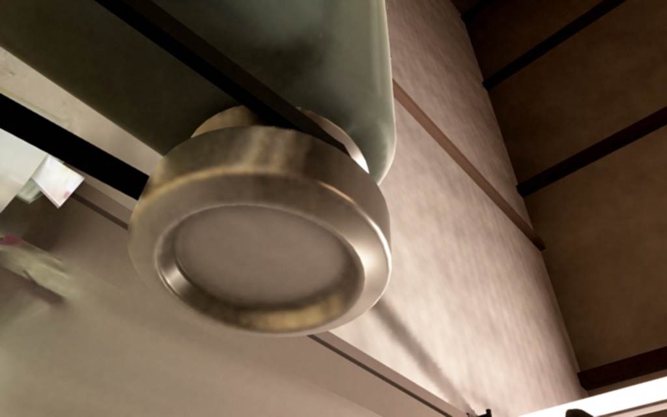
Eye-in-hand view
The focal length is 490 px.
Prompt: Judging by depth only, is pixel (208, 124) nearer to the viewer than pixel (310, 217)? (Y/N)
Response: N

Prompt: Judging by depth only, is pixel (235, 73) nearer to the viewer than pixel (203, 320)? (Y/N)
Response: Y

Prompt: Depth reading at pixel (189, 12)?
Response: 0.155 metres

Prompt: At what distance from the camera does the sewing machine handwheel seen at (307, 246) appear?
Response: 0.155 metres

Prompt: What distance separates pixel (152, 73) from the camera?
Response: 0.171 metres

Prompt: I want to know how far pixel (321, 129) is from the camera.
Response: 0.164 metres

